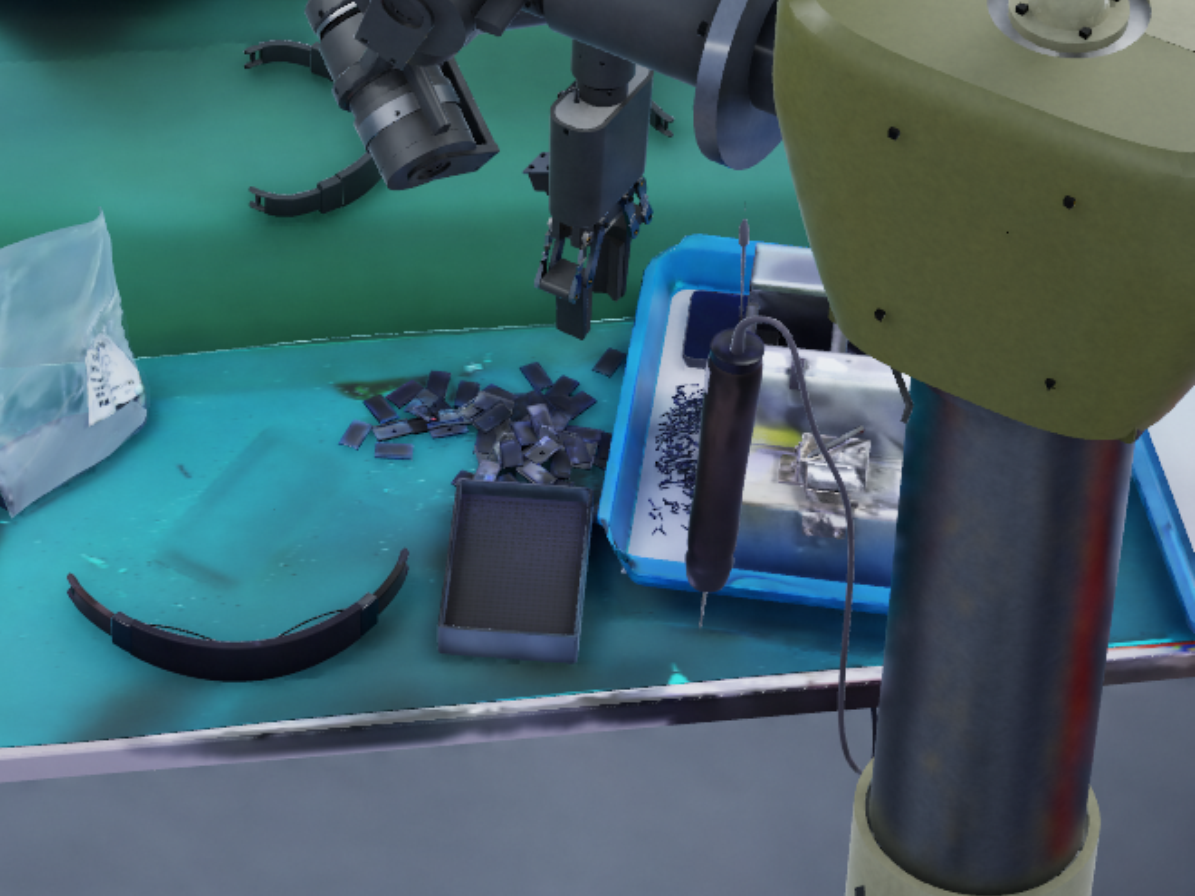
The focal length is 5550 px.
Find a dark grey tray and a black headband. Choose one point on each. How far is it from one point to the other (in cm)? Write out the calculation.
Dark grey tray: at (498, 556), depth ≈ 393.6 cm
Black headband: at (310, 654), depth ≈ 386.7 cm
Offset across the image ≈ 14.8 cm
Depth offset = 393.6 - 386.7 = 6.9 cm
Straight-line distance = sqrt(offset across the image^2 + depth offset^2) = sqrt(14.8^2 + 6.9^2) = 16.3 cm
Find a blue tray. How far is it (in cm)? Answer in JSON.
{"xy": [665, 292], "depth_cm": 414.7}
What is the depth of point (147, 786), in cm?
486.1
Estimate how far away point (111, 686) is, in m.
3.863
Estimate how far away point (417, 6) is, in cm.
329.7
